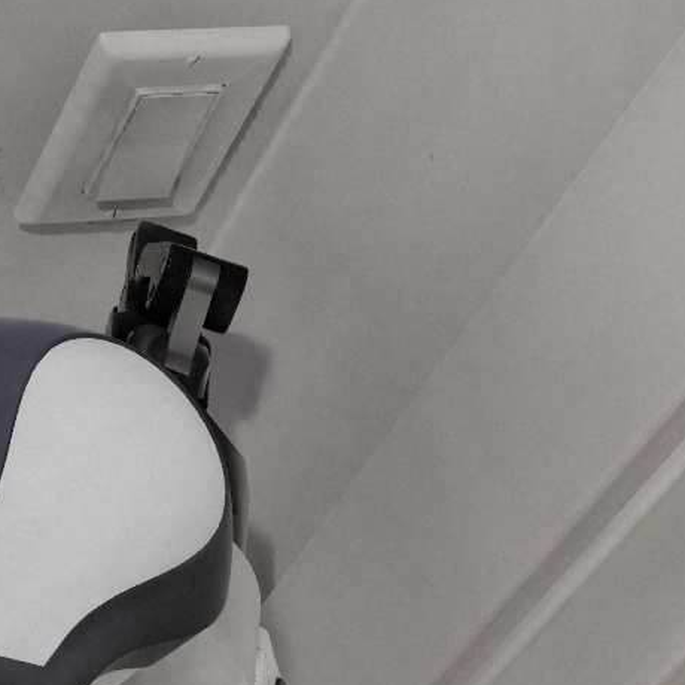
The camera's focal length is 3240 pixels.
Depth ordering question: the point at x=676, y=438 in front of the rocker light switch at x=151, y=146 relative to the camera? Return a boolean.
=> true
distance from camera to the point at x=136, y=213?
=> 117.9 cm
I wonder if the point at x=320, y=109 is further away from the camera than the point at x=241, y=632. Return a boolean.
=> true
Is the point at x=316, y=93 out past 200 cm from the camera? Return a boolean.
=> false
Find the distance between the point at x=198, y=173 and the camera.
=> 116.6 cm
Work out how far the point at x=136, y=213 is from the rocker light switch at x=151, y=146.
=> 4.9 cm
